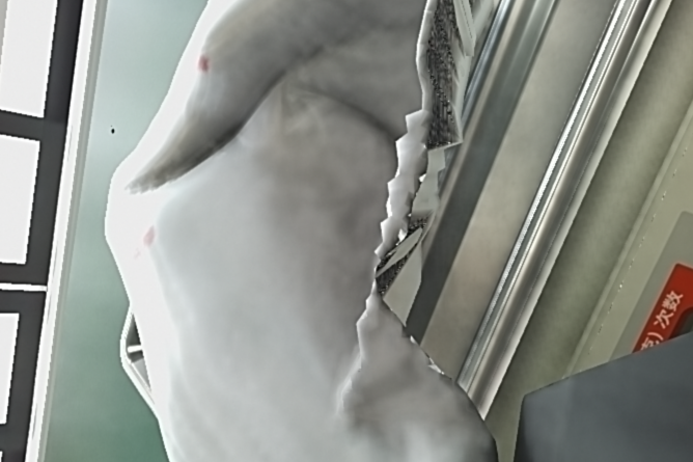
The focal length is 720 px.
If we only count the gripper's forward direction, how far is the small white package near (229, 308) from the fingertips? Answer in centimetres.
6.5 cm.
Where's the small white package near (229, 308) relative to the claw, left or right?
Left.
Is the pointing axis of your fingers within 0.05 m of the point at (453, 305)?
No.
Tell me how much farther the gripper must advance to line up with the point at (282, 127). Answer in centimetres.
12.9 cm.
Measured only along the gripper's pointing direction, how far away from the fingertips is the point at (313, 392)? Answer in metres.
0.023 m.
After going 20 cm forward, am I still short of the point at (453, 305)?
No.
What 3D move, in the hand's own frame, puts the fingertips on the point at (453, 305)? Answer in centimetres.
4.9 cm right / 6.3 cm down / 14.1 cm forward.
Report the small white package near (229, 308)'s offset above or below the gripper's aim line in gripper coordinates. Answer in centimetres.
2.0 cm down.
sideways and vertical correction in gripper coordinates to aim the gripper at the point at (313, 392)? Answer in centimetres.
0.8 cm right / 1.2 cm down.
